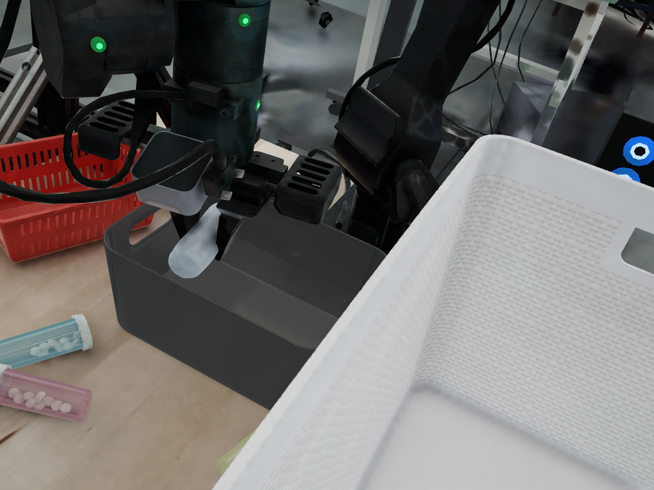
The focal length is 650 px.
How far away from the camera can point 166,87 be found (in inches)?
15.85

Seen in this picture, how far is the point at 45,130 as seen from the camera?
691 mm

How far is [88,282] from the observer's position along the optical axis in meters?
0.55

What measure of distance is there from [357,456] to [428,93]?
0.28m

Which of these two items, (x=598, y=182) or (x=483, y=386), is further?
(x=483, y=386)

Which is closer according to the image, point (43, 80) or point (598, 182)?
point (598, 182)

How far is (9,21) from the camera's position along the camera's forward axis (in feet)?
1.03

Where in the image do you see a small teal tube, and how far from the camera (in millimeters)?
(30,342), 456 millimeters

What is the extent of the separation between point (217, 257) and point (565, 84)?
6.204 feet

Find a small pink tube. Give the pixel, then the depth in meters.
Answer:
[15, 385], 0.424 meters

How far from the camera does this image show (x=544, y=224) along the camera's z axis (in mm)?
427

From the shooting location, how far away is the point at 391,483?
1.457 feet

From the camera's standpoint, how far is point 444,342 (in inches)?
19.55

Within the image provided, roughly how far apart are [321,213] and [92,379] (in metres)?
0.21

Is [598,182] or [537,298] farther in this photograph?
[537,298]

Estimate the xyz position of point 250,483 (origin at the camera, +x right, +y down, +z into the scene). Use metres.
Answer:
(-0.023, 0.072, 0.197)

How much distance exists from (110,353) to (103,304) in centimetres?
5.6

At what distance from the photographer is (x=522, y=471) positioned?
0.47 meters

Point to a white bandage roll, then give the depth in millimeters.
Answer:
[197, 254], 467 millimeters

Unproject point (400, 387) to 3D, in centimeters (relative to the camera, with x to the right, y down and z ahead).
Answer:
(5.1, 10.0, 45.4)
